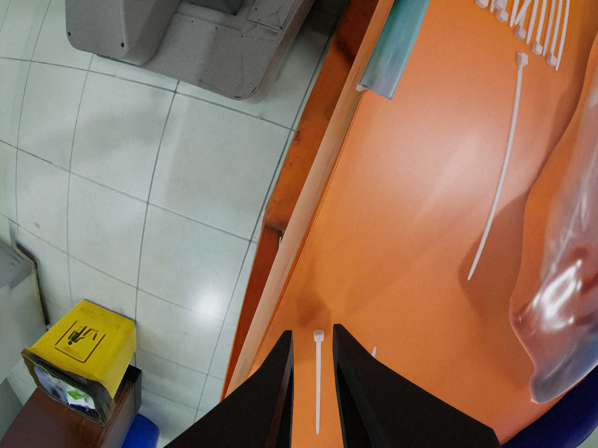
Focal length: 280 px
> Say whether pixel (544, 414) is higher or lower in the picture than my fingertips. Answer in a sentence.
In the picture, pixel (544, 414) appears lower than the fingertips.
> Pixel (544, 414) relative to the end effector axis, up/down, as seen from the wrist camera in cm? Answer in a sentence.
Relative to where the jaws point in the wrist view, pixel (544, 414) is 18.3 cm down.
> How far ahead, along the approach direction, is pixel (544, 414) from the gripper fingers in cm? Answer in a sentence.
Ignoring sideways offset, pixel (544, 414) is ahead of the fingertips along the tool axis by 0.8 cm.
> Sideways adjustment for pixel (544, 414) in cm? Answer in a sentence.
I need to move sideways to line up with pixel (544, 414), and the move is 27.0 cm right.
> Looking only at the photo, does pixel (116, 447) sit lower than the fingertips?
Yes.
